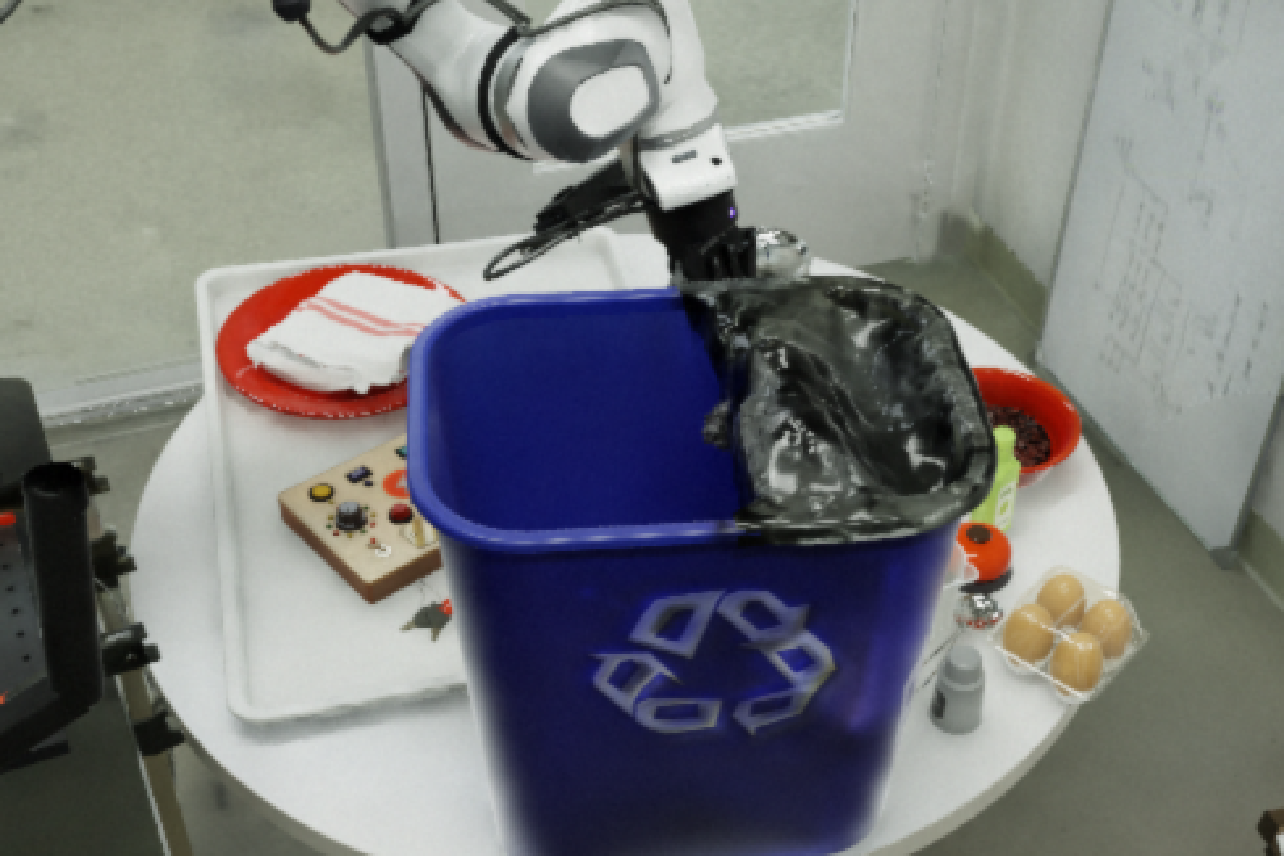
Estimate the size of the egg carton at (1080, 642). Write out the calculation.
Actual size ≈ 10.3 cm
Edges: (1023, 593), (1116, 674)
Size in the image = sqrt((1116 - 1023)^2 + (674 - 593)^2) = 123 px
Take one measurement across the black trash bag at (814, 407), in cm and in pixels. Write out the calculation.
Actual size ≈ 18.5 cm
Edges: (704, 419), (979, 391)
Size in the image = sqrt((979 - 704)^2 + (419 - 391)^2) = 276 px
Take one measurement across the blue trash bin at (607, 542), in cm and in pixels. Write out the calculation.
Actual size ≈ 32.2 cm
Edges: (451, 601), (955, 540)
Size in the image = sqrt((955 - 451)^2 + (601 - 540)^2) = 508 px
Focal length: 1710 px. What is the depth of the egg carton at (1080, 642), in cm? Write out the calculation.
Depth = focal length * actual size / size in the image = 1710 * 10.3 / 123 = 143.2 cm
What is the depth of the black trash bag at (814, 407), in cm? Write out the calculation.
Depth = focal length * actual size / size in the image = 1710 * 18.5 / 276 = 114.6 cm
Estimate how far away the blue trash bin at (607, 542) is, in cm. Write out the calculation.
Depth = focal length * actual size / size in the image = 1710 * 32.2 / 508 = 108.4 cm
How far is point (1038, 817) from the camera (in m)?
2.279
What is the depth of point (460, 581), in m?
1.069
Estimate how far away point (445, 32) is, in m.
1.315
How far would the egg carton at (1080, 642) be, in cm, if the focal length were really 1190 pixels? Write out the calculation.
Depth = focal length * actual size / size in the image = 1190 * 10.3 / 123 = 99.7 cm
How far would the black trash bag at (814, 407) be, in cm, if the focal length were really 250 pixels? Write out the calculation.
Depth = focal length * actual size / size in the image = 250 * 18.5 / 276 = 16.8 cm
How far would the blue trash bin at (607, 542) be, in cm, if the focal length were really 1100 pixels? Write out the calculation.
Depth = focal length * actual size / size in the image = 1100 * 32.2 / 508 = 69.7 cm
